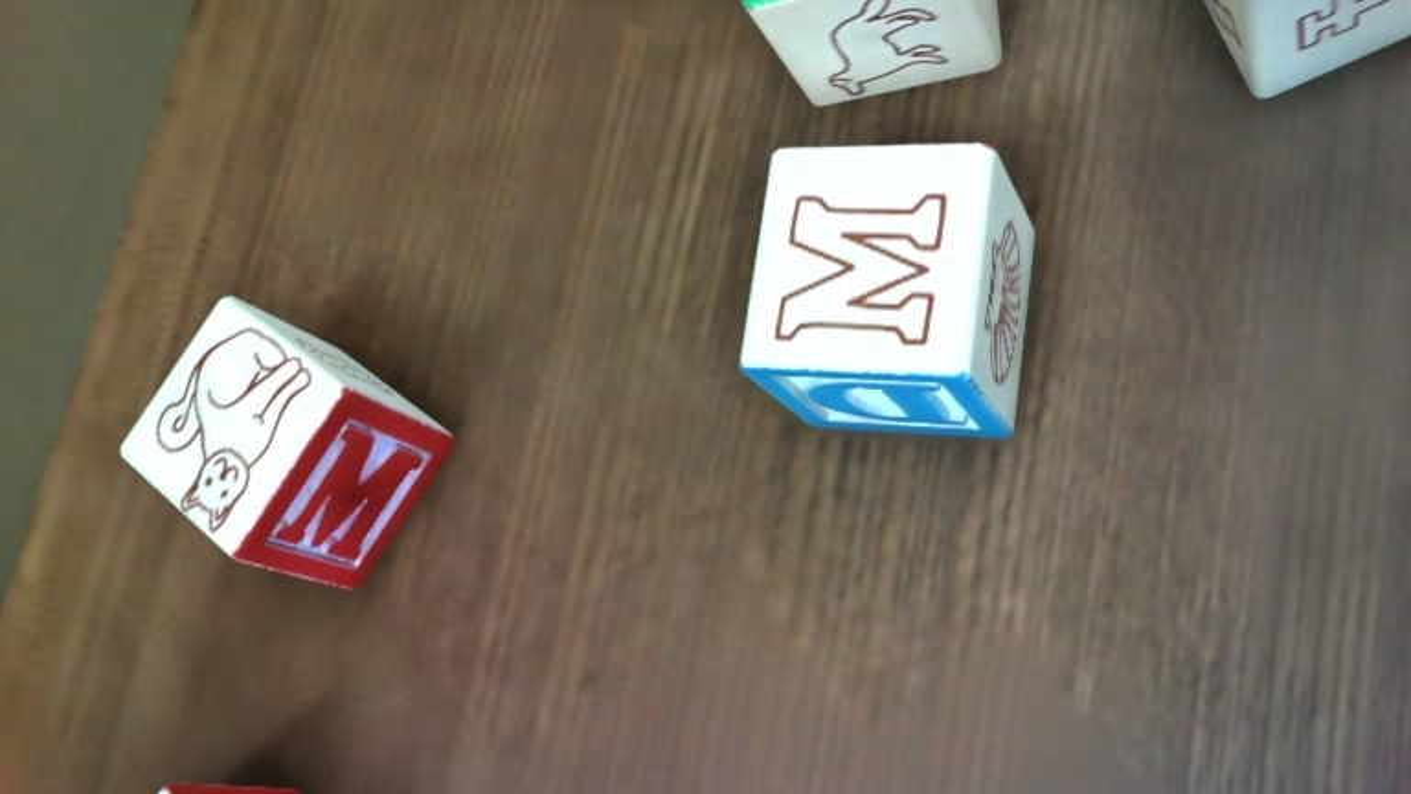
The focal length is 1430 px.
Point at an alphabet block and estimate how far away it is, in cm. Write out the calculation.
Pixel: (239, 410)
Endpoints: (169, 375), (397, 529)
Size in pixels = √((397 - 169)² + (529 - 375)²) = 275 px
Physical size ≈ 4.2 cm
Depth = focal length · physical size / size in pixels = 1430 · 4.2 / 275 = 21.8 cm
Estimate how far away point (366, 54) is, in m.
0.261
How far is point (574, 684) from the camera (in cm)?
20.9
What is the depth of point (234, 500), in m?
0.205
